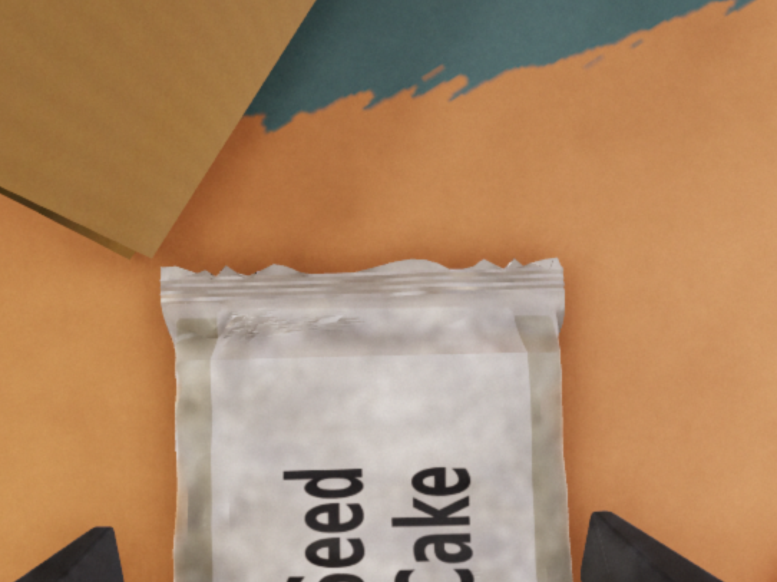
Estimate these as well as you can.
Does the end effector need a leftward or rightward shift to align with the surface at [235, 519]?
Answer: left
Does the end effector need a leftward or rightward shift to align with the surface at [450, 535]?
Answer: right
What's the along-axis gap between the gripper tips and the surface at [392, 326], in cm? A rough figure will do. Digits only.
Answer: 3
